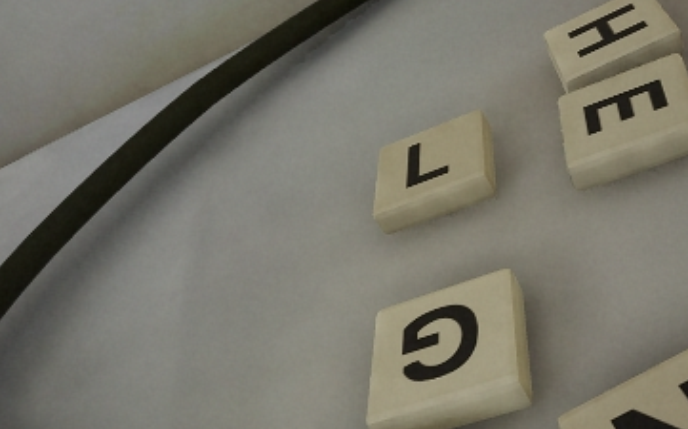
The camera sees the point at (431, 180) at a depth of 12.1 cm.
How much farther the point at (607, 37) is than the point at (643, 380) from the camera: 4.9 cm.
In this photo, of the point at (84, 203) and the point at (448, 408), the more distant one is the point at (84, 203).
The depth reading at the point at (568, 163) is 10.9 cm.
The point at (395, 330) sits 10.1 cm from the camera.
